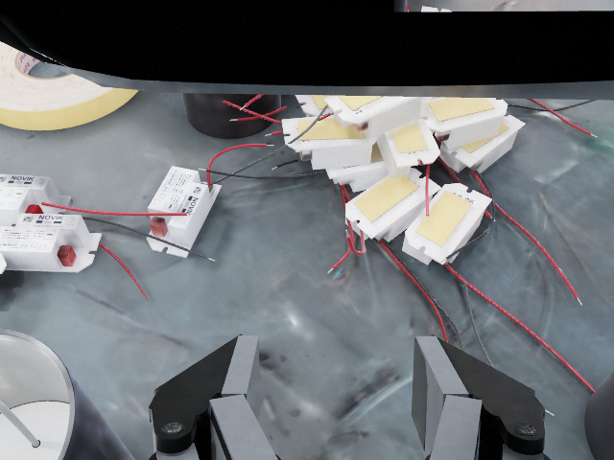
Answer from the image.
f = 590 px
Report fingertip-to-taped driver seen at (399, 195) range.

~360 mm

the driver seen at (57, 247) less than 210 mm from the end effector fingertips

no

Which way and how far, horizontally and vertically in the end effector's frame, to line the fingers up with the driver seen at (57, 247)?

left: 220 mm and down: 36 mm

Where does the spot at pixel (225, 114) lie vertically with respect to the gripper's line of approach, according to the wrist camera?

up: 73 mm

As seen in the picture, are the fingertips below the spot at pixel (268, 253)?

yes

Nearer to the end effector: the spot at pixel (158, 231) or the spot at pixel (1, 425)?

the spot at pixel (1, 425)

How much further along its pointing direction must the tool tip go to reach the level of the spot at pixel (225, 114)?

~429 mm

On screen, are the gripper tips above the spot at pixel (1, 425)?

yes

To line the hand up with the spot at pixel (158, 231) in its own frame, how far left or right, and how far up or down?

left: 140 mm and down: 28 mm

